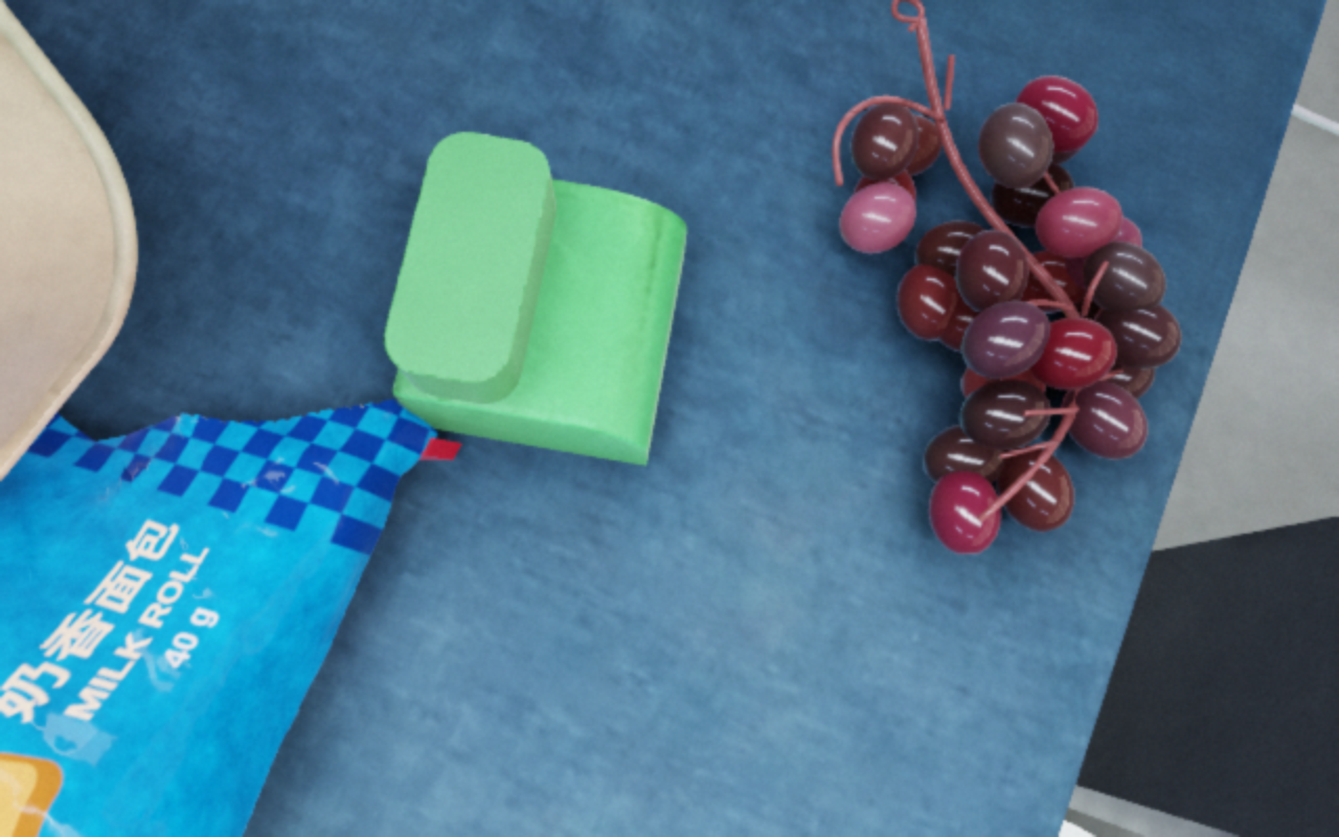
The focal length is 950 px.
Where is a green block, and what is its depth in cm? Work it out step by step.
Pixel: (505, 256)
Edges: (399, 270), (673, 319)
Span in the image = sqrt((673 - 399)^2 + (319 - 270)^2) = 278 px
Actual span: about 6.9 cm
Distance = focal length * actual span / span in the image = 950 * 6.9 / 278 = 23.6 cm
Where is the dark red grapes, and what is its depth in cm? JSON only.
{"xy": [1120, 335], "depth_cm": 24.2}
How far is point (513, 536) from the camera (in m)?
0.256
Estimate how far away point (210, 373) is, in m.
0.264
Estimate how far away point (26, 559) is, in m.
0.207
